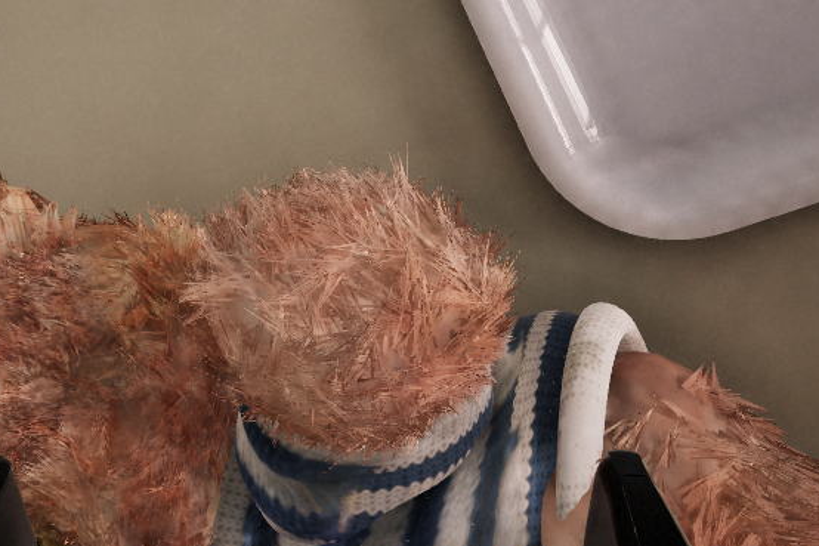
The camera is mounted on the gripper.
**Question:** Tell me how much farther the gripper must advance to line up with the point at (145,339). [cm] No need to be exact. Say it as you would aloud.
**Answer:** Six centimetres.

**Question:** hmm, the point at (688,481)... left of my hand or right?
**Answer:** Right.

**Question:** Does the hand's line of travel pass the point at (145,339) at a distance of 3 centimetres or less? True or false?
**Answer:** False.

